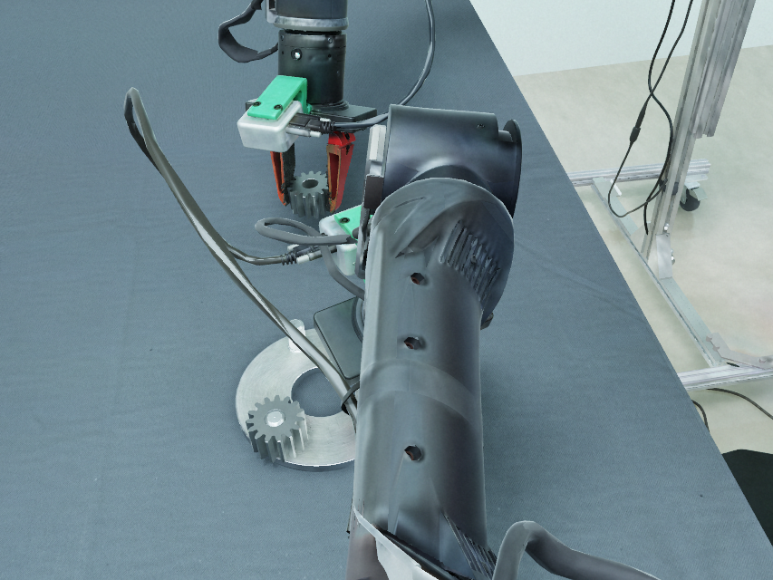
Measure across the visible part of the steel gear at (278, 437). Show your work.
Physical span ≈ 4.4 cm
Edge pixels: (272, 401), (283, 461)
Apparent span = √((283 - 272)² + (461 - 401)²) = 61 px
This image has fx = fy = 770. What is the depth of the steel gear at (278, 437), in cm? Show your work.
Depth = focal length × physical span / apparent span = 770 × 4.4 / 61 = 55.5 cm
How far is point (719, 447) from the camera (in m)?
1.576
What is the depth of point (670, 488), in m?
0.522
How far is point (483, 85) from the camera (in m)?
0.940
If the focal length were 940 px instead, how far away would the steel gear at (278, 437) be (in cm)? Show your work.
Depth = focal length × physical span / apparent span = 940 × 4.4 / 61 = 67.8 cm
